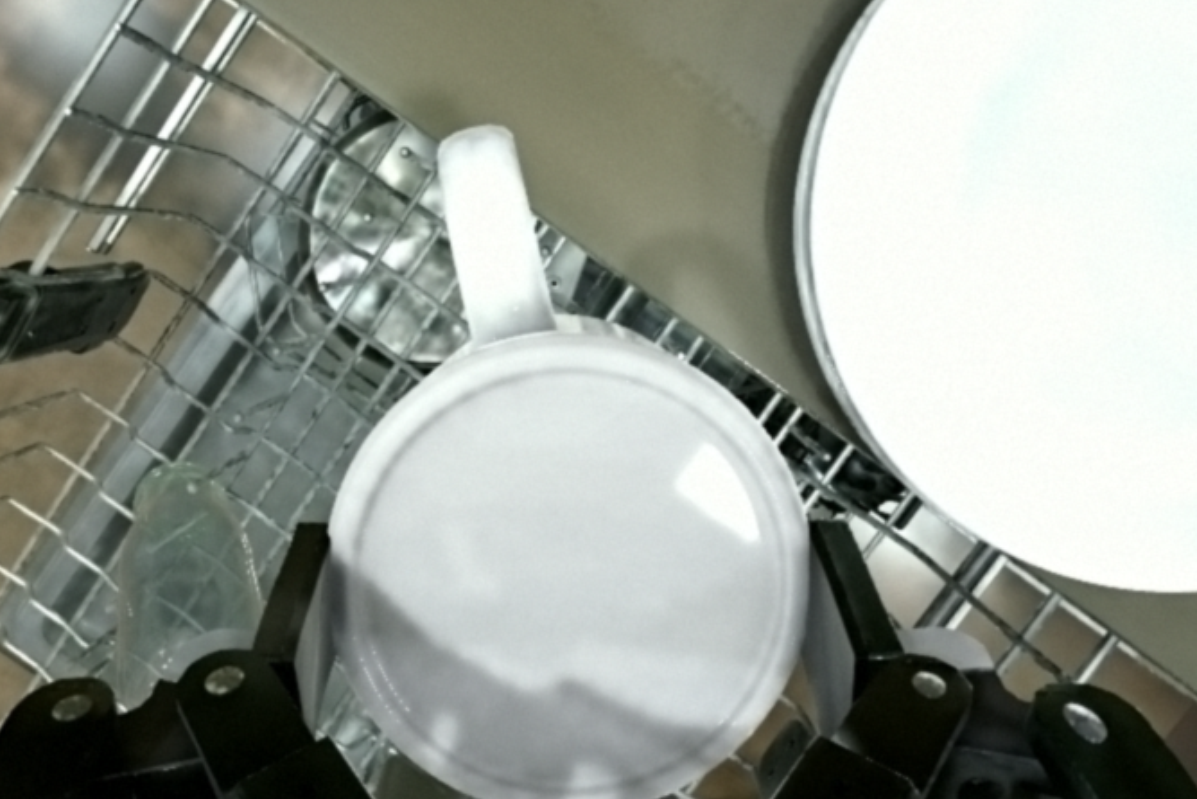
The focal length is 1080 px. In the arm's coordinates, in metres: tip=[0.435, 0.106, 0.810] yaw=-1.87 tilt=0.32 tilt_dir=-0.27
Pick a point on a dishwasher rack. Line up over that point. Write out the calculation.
Dishwasher rack: at (17, 327)
Spot straight below the gripper: (561, 310)
Gap right in the picture ≈ -0.259 m
Gap up in the picture ≈ 0.018 m
Picture right, in the arm's axes = (cos(yaw), sin(yaw)) = (cos(-1.87), sin(-1.87)) = (-0.295, -0.956)
Picture up, in the arm's axes = (-sin(yaw), cos(yaw)) = (0.956, -0.295)
Move = gap right · picture right + gap up · picture up = -0.259 · (-0.295, -0.956) + 0.018 · (0.956, -0.295) = (0.094, 0.242) m
New position = tip + move = (0.435, 0.106) + (0.094, 0.242) = (0.529, 0.348) m
Distance to move = √(0.094² + 0.242²) = 0.260 m
Lined up to begin with (within 0.02 m)? 0.260 ≥ 0.02, so no
